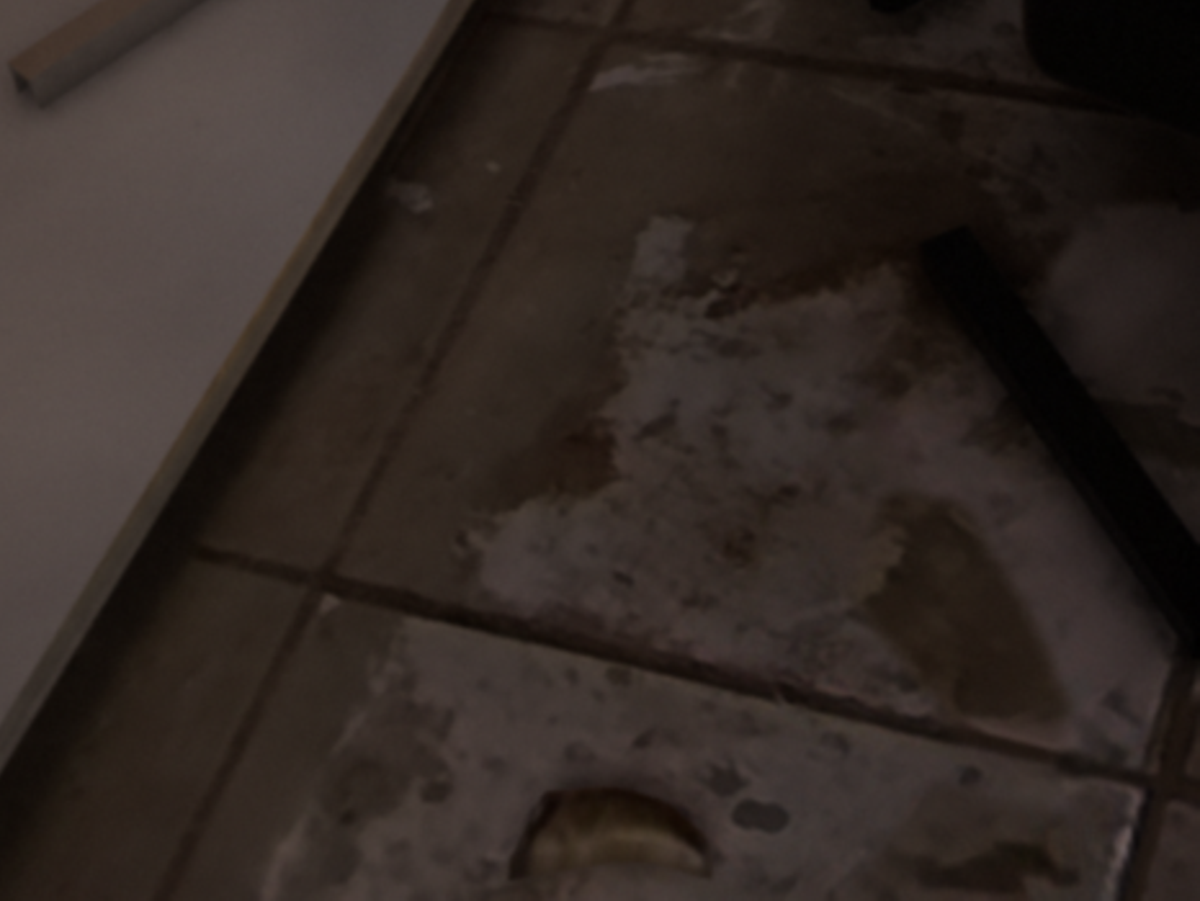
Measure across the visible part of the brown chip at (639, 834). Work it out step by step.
Physical span ≈ 6.0 cm
Edge pixels: (523, 834), (704, 834)
Apparent span = 704 − 523 = 181 px
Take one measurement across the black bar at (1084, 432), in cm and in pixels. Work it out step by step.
Physical span ≈ 2.3 cm
Edge pixels: (1052, 455), (1107, 417)
Apparent span = √((1107 − 1052)² + (455 − 417)²) = 67 px
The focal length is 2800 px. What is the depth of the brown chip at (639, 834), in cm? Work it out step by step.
Depth = focal length × physical span / apparent span = 2800 × 6.0 / 181 = 92.8 cm
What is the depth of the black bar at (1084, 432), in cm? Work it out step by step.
Depth = focal length × physical span / apparent span = 2800 × 2.3 / 67 = 96.1 cm
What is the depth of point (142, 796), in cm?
97.1
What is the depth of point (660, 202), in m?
1.118
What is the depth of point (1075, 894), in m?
0.879
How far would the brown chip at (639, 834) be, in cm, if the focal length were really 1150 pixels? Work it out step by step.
Depth = focal length × physical span / apparent span = 1150 × 6.0 / 181 = 38.1 cm
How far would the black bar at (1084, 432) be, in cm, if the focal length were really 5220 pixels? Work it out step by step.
Depth = focal length × physical span / apparent span = 5220 × 2.3 / 67 = 179.2 cm
